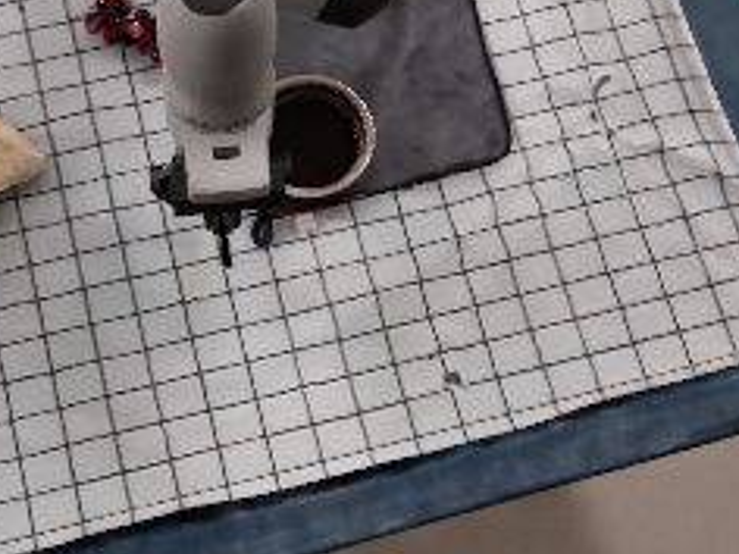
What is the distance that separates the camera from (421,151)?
127.6 centimetres

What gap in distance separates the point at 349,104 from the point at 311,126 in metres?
0.04

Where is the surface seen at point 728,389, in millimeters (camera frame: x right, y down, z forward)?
(354, 113, 1233)

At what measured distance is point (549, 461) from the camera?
119.3 cm

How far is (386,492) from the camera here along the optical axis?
1.17 m

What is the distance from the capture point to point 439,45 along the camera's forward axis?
4.321 ft

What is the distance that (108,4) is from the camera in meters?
1.28

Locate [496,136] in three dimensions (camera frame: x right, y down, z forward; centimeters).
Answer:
(13.0, -14.6, 128.9)

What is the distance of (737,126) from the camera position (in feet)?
4.35

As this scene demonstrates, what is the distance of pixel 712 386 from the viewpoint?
1.23 m

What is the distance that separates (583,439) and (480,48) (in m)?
0.43

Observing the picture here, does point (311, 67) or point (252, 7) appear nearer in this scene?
point (252, 7)

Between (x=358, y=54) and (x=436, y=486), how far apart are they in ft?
1.52

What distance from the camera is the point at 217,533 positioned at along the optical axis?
1.14 meters

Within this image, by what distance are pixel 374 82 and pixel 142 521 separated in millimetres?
517

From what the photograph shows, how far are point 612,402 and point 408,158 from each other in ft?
1.06

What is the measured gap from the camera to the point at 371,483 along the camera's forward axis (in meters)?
1.17

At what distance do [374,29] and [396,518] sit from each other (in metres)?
0.52

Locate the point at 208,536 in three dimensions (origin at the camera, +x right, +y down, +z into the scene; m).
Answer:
(-0.154, 0.249, 1.138)
